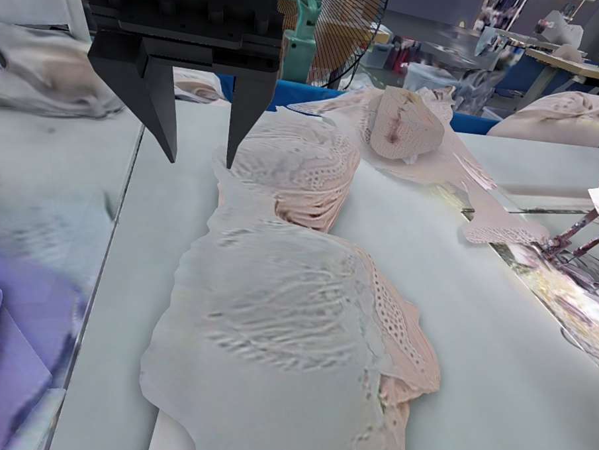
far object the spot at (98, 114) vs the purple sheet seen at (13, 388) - The spot at (98, 114)
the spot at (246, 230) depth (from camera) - 199 millimeters
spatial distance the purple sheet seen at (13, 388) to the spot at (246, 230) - 151 millimeters
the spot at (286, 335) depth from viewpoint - 153 millimeters
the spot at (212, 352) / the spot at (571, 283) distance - 375 millimeters
